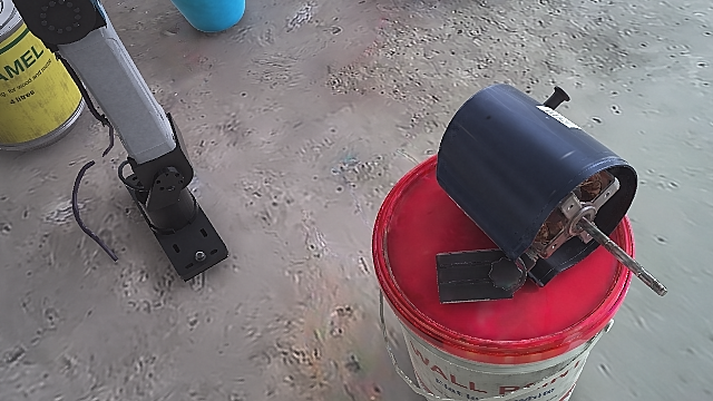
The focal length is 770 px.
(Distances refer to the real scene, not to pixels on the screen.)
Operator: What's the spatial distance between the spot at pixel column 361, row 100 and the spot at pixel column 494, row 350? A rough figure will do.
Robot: Roughly 24 inches in a straight line.
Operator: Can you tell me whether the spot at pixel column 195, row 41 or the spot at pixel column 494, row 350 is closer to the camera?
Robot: Looks like the spot at pixel column 494, row 350.
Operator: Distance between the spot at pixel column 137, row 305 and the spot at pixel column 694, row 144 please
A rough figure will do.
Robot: roughly 30 inches
